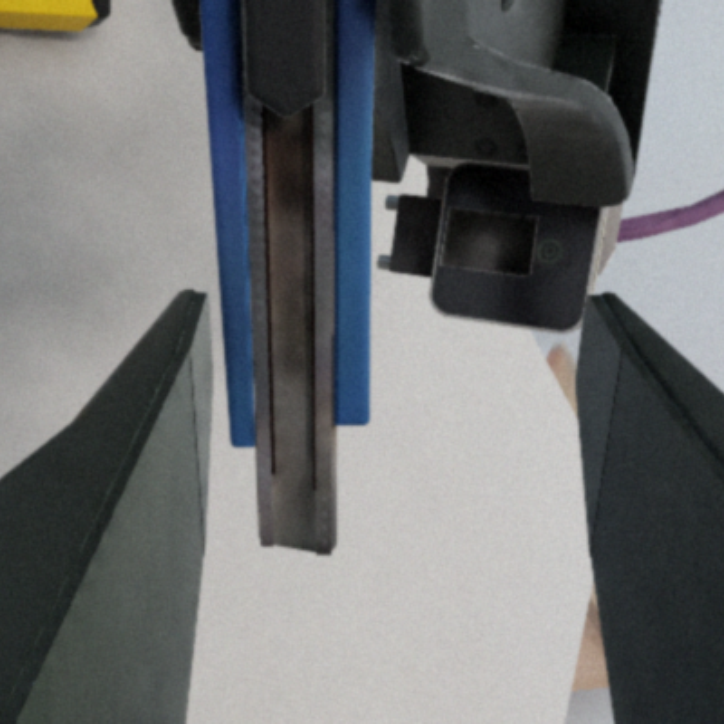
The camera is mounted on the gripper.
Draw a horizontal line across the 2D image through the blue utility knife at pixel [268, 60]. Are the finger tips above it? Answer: No.
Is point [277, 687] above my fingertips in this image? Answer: No.
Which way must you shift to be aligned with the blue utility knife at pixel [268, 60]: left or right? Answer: To reach the blue utility knife at pixel [268, 60], the hand has to go left.
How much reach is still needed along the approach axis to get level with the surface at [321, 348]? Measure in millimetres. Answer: Along the gripper's pointing direction, the surface at [321, 348] lies ahead of the fingertips by 8 mm.
